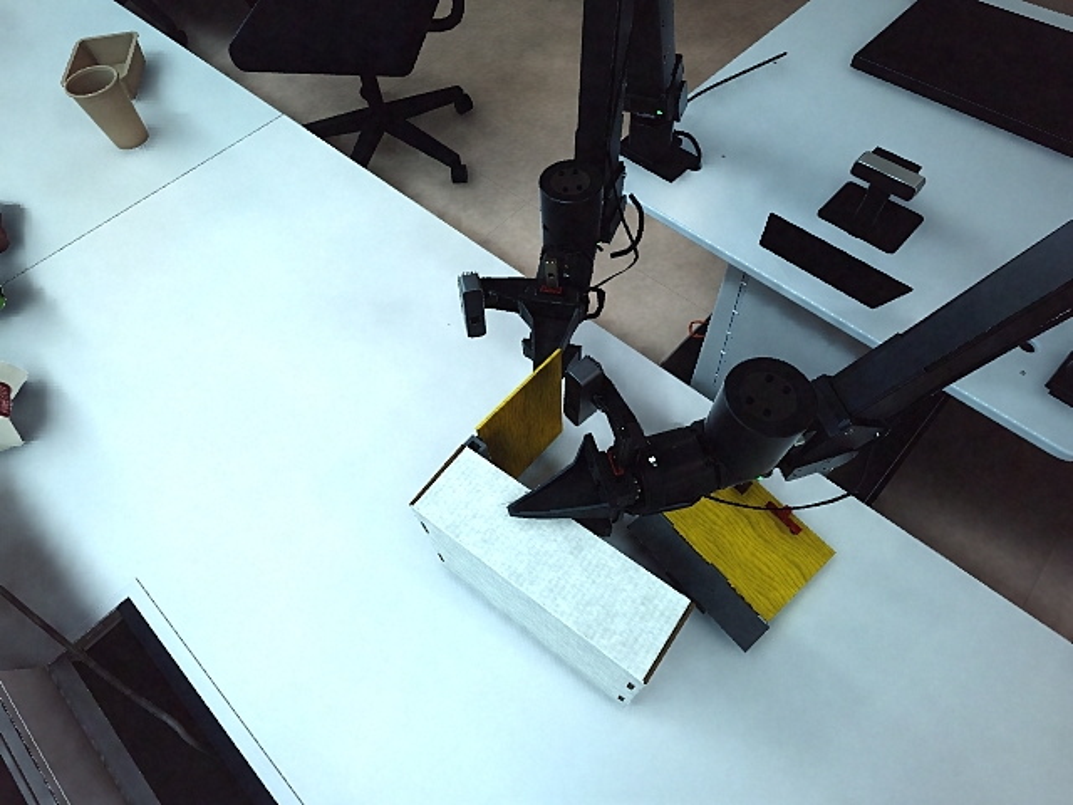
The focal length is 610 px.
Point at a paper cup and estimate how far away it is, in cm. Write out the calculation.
Pixel: (88, 83)
Endpoints: (94, 122), (125, 92)
Apparent span = √((125 − 94)² + (122 − 92)²) = 43 px
Actual span ≈ 6.5 cm
Distance from the camera = focal length × actual span ÷ apparent span = 610 × 6.5 ÷ 43 = 92.2 cm
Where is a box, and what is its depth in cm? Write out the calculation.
Pixel: (632, 612)
Endpoints: (424, 488), (662, 657)
Apparent span = √((662 − 424)² + (657 − 488)²) = 292 px
Actual span ≈ 21.0 cm
Distance from the camera = focal length × actual span ÷ apparent span = 610 × 21.0 ÷ 292 = 43.9 cm
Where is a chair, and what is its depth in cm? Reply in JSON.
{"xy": [267, 47], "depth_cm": 155.4}
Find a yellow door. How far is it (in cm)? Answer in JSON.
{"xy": [508, 448], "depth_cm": 57.9}
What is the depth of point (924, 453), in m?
1.44
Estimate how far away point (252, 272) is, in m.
0.82
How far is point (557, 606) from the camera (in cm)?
42.6
